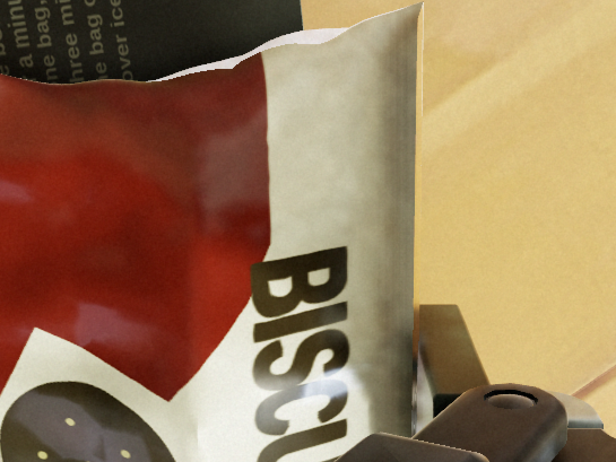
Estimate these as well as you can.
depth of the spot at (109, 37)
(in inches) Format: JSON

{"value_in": 6.7}

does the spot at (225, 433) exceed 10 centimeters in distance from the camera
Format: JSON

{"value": true}

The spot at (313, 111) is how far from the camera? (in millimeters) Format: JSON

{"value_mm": 145}

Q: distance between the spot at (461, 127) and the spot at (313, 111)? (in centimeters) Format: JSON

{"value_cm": 12.9}

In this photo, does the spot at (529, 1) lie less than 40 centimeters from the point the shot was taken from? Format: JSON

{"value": true}

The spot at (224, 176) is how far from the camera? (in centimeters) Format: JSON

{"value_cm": 14.2}

